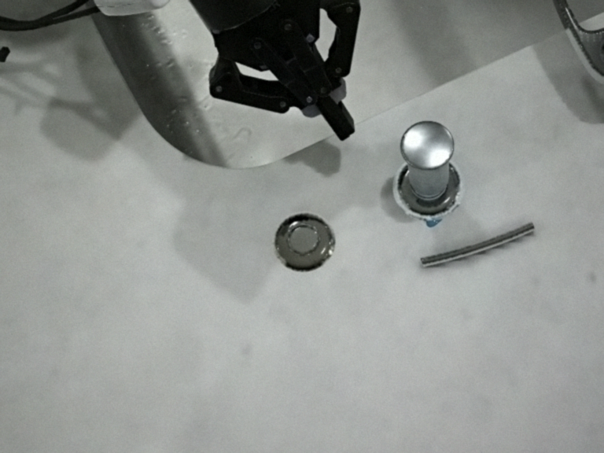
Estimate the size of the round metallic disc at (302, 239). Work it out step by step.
Real size ≈ 2.3 cm
Opposite edges: (287, 239), (319, 239)
Size in pixels = 319 - 287 = 32 px
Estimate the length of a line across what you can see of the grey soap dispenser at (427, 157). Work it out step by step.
Real size ≈ 3.4 cm
Opposite edges: (407, 164), (453, 150)
Size in pixels = √((453 - 407)² + (164 - 150)²) = 48 px
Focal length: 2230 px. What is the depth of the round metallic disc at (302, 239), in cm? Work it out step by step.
Distance = focal length × real size / size in pixels = 2230 × 2.3 / 32 = 160.3 cm
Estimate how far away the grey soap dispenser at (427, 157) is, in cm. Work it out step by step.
Distance = focal length × real size / size in pixels = 2230 × 3.4 / 48 = 158.0 cm
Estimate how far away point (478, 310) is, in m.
1.610
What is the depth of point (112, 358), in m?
1.621
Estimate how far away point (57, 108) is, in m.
1.691
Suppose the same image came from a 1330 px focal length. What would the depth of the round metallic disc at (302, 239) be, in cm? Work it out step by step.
Distance = focal length × real size / size in pixels = 1330 × 2.3 / 32 = 95.6 cm
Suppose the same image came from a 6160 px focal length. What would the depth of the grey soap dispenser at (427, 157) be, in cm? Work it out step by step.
Distance = focal length × real size / size in pixels = 6160 × 3.4 / 48 = 436.3 cm
